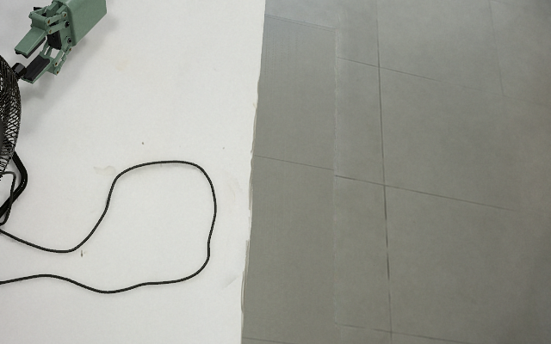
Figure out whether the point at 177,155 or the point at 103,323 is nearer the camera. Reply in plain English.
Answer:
Looking at the point at 103,323 and the point at 177,155, what sits nearer the lens is the point at 103,323.
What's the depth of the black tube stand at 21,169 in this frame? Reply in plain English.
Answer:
The estimated depth of the black tube stand at 21,169 from the camera is 129 cm.
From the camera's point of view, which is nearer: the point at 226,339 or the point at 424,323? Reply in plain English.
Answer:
Checking the point at 226,339 against the point at 424,323, the one with less depth is the point at 226,339.
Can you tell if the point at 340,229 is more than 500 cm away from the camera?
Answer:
no
